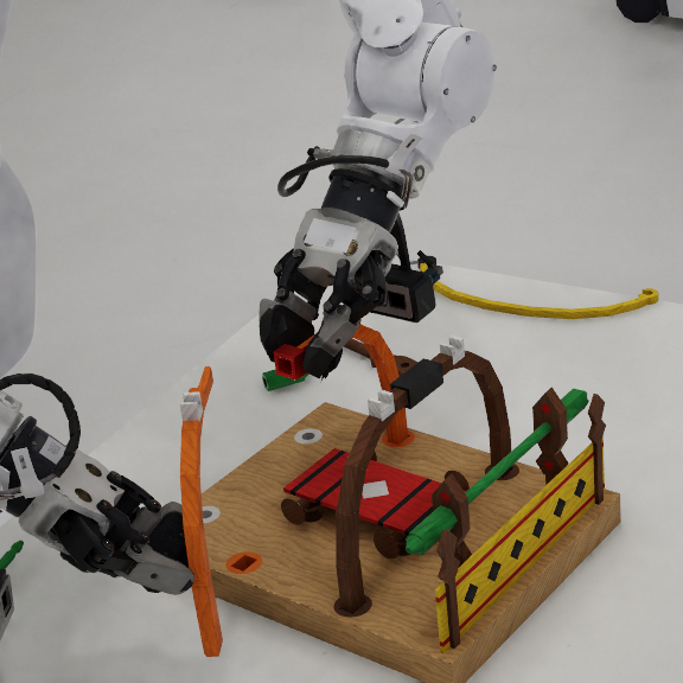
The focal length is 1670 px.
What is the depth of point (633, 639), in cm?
120.0
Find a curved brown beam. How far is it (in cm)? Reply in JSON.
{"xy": [345, 510], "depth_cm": 117.2}
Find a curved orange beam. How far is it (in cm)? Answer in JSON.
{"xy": [192, 489], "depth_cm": 111.1}
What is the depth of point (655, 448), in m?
1.416
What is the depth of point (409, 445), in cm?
139.6
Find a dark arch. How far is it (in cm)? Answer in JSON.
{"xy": [495, 400], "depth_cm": 130.5}
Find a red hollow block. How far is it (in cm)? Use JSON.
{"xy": [285, 359], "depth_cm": 126.4}
